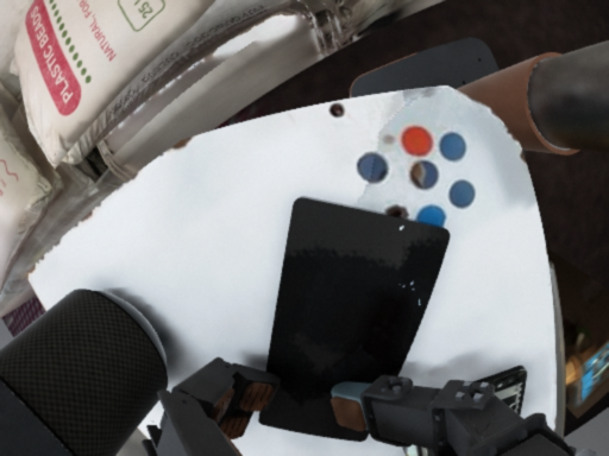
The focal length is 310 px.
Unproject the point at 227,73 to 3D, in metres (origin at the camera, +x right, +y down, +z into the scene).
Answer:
(-0.204, -0.413, 0.732)

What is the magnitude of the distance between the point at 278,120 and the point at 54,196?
1150 millimetres

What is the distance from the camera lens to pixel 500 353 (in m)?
0.141

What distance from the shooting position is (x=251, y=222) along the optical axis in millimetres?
138

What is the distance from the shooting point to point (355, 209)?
0.125m

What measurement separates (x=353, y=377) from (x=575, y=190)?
1.623m

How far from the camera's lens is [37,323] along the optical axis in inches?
4.27

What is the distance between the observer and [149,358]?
0.138m

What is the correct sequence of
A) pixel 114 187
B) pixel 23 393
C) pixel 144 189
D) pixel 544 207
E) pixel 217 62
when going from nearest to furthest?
pixel 23 393 → pixel 144 189 → pixel 217 62 → pixel 114 187 → pixel 544 207

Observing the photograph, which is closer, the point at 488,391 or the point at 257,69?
the point at 488,391

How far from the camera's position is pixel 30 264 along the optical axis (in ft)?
3.364

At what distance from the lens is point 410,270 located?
0.130 m

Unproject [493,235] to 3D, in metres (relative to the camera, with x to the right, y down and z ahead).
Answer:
(0.088, 0.004, 0.125)

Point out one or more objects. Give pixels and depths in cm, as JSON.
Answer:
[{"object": "black phone screen", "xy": [355, 299], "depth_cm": 13.7}]

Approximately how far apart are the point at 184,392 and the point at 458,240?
13.1cm

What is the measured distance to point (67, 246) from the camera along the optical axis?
15.9 centimetres

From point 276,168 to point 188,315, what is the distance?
0.311 ft

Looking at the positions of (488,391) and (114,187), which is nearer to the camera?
(488,391)
